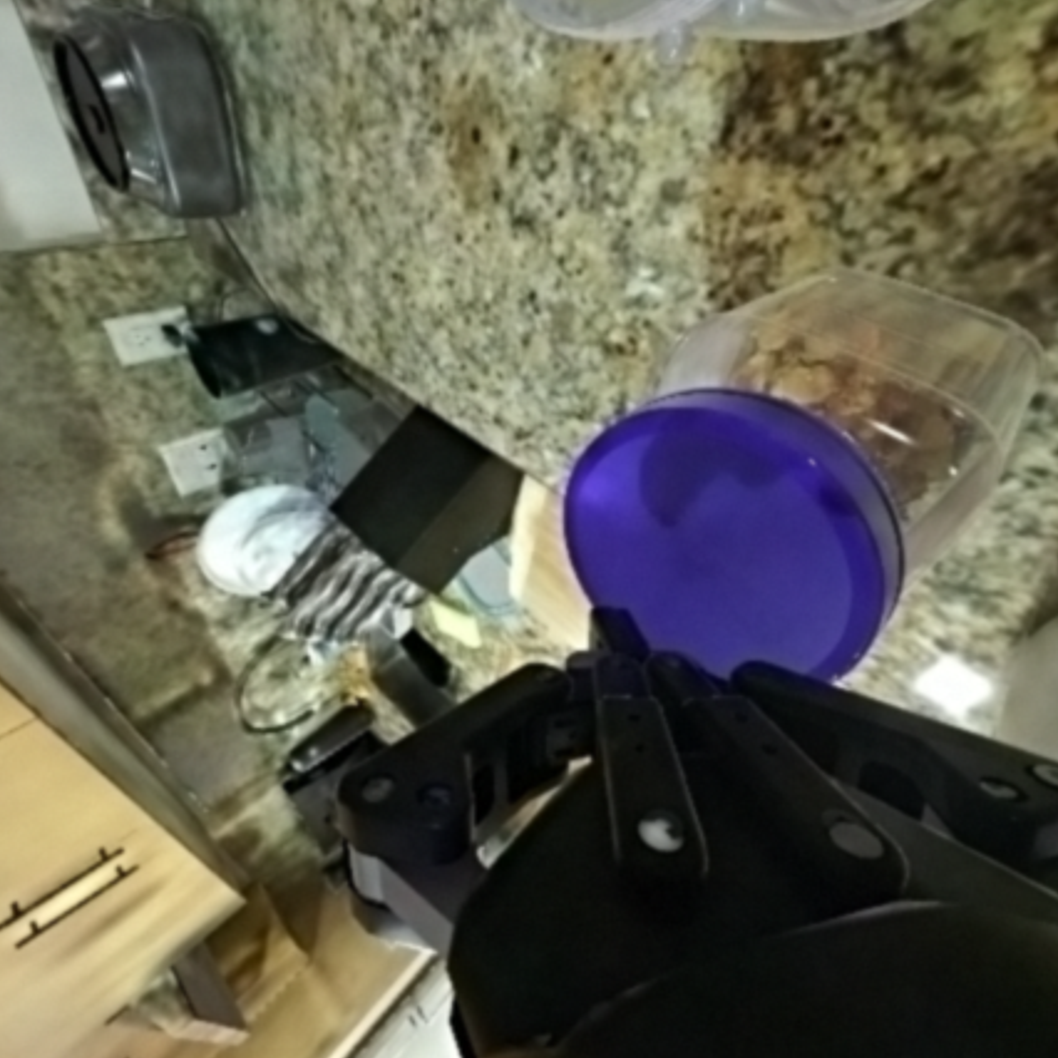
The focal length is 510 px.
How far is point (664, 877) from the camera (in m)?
0.065
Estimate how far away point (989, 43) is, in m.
0.188
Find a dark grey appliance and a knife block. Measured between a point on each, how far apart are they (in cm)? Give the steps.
Dark grey appliance: at (160, 83), depth ≈ 48.2 cm
Knife block: at (435, 517), depth ≈ 53.8 cm
Offset in the image plane ≈ 47.8 cm
Depth offset = 53.8 − 48.2 = 5.6 cm
Total distance = √(offset in the image plane² + depth offset²) = √(47.8² + 5.6²) = 48.1 cm
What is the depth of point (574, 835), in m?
0.078
